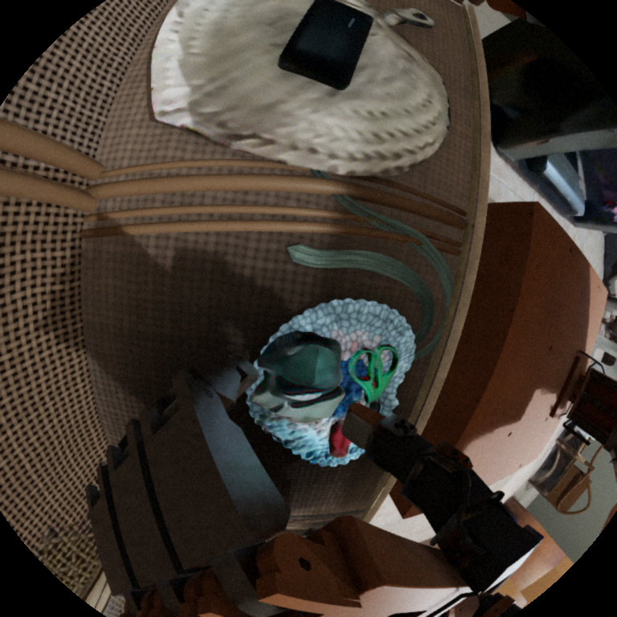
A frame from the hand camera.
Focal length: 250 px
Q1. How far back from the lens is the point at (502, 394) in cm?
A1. 29.3 centimetres

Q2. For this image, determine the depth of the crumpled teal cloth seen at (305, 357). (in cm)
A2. 21.9 centimetres

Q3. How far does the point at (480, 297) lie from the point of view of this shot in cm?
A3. 31.5 centimetres

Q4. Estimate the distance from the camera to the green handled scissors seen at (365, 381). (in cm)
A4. 24.9 centimetres

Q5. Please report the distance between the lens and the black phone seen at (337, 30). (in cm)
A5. 13.2 centimetres

